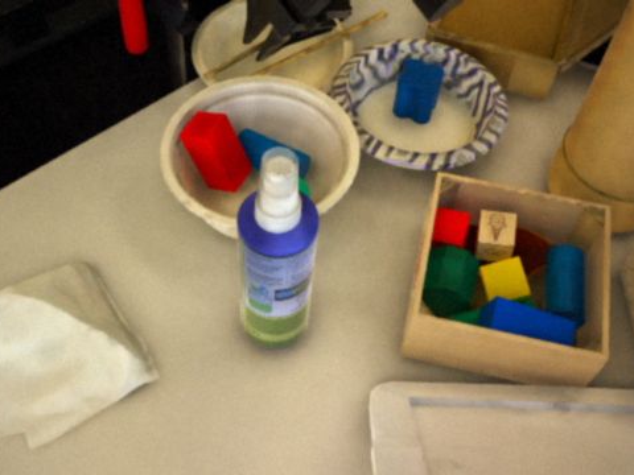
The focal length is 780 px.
[request] Find the distance between the wooden chopstick at (x=247, y=52) and the camera.
[reply] ~715 mm.
[request] Give the 3D distance separating the blue block at (x=423, y=93) and the white napkin at (x=64, y=375).
[reply] ~368 mm.
[request] What's farther from the viewpoint: the purple spray bottle at (x=285, y=306) or the blue block at (x=423, y=93)?
[reply] The blue block.
[request] What depth does the camera see the blue cylinder at (x=560, y=268) at?
[reply] ~586 mm.
[request] Could you tell me how far apart the wooden chopstick at (x=247, y=52) and the surface at (x=85, y=45) really are?
[reply] ~1222 mm.
[request] How much farther off is the surface at (x=85, y=45) than the surface at (x=484, y=326)?
[reply] ~1266 mm.
